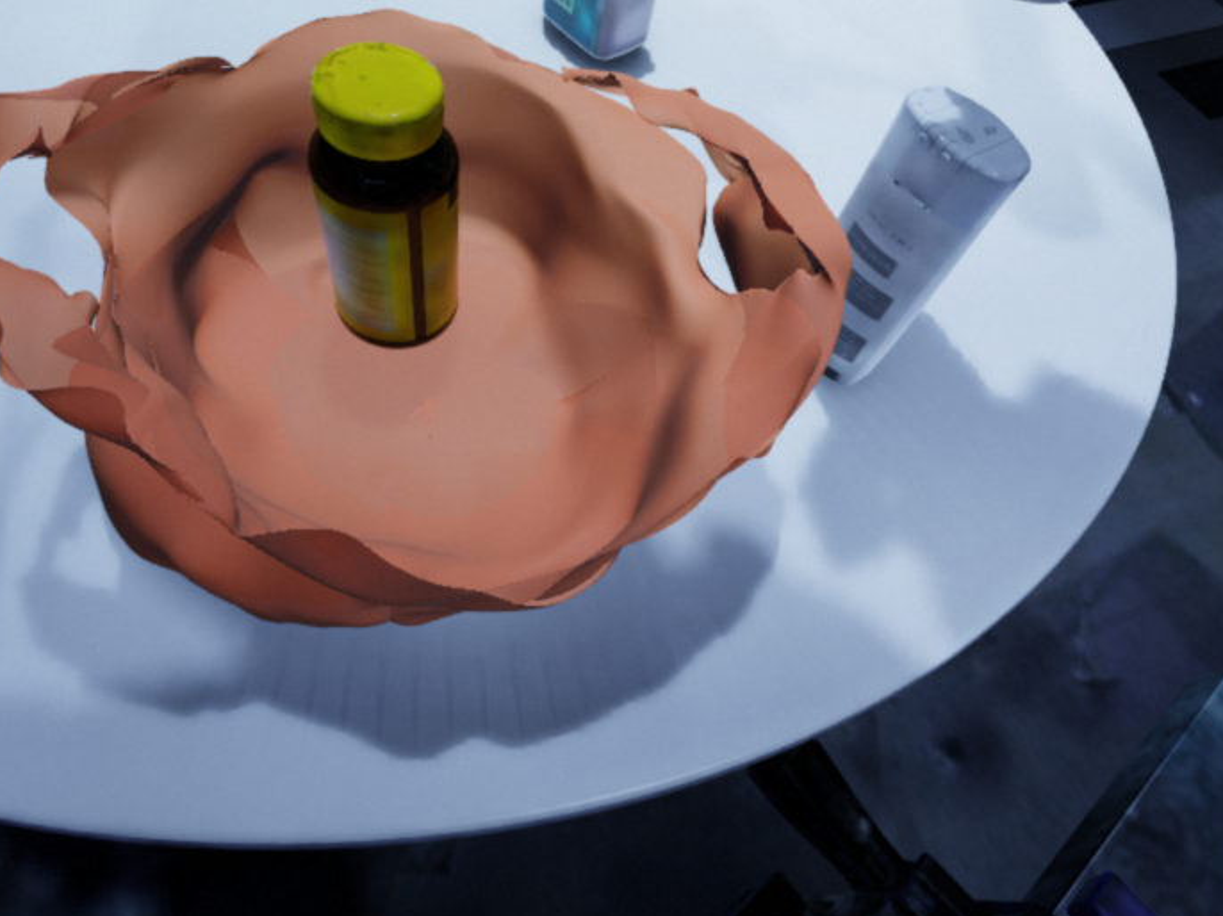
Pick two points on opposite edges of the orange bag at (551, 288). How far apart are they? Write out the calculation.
Physical size ≈ 22.1 cm
Endpoints: (30, 394), (843, 229)
Size in pixels = sqrt((843 - 30)^2 + (394 - 229)^2) = 830 px
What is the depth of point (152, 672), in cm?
24.4
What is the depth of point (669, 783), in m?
0.25
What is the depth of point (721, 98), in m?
0.44
